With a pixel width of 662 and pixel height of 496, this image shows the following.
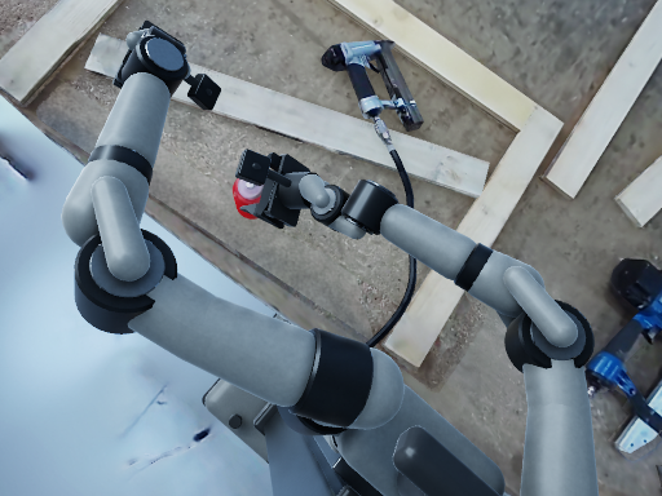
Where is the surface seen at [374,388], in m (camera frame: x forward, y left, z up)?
(0.495, -0.042, -0.137)

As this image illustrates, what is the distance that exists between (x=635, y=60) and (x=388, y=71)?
23.68 inches

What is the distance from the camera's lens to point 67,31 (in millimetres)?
984

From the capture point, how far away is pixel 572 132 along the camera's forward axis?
1.13 meters

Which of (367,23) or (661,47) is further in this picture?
(661,47)

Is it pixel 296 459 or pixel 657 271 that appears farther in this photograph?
pixel 657 271

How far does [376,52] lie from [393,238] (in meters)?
0.55

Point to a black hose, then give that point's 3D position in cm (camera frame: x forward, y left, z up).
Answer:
(389, 326), at (94.2, -10.9, -14.5)

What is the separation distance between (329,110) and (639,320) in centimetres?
76.3

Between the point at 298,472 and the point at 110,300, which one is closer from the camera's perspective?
the point at 110,300

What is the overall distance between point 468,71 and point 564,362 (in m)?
0.73

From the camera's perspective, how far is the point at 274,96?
1.03 meters

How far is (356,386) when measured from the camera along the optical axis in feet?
1.59

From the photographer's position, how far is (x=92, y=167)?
0.50 meters

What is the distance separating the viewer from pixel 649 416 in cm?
101.5

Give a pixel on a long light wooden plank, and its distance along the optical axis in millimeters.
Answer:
(599, 127), 1130 millimeters

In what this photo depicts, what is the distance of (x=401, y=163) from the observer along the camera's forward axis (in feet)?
3.30

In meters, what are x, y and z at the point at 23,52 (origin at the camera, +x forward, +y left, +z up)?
(0.964, 0.583, 0.372)

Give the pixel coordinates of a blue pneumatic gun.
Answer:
[601, 376]

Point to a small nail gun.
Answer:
[347,54]

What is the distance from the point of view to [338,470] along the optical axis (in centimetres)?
68.2
